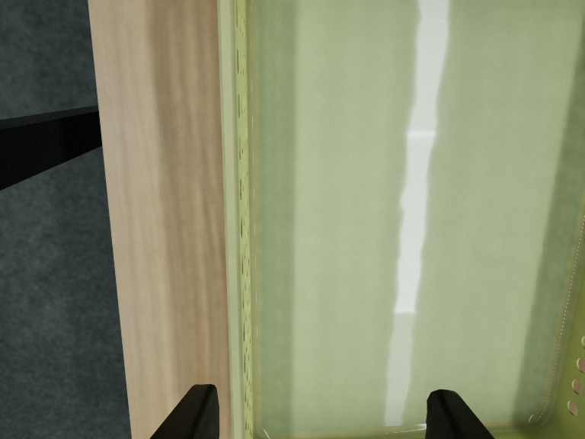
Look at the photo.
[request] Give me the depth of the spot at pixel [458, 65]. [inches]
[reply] 8.9in.
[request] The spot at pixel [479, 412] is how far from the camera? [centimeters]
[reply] I'd say 29.1cm.
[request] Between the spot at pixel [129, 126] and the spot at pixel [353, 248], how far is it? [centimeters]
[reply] approx 13.2cm
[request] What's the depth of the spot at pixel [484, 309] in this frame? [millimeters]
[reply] Its depth is about 269mm.
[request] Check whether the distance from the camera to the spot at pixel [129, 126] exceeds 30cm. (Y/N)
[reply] N
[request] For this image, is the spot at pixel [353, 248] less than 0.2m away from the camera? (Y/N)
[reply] N
